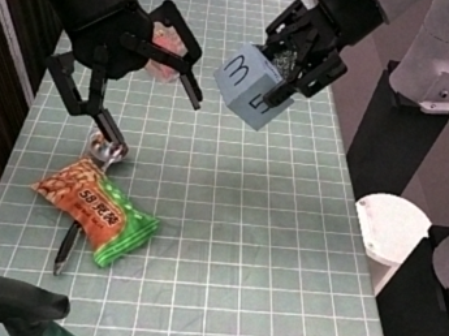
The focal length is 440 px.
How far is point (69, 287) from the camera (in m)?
0.625
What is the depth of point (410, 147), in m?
1.082
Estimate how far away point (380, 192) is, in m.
1.214
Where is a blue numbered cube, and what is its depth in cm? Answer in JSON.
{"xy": [247, 73], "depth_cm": 55.2}
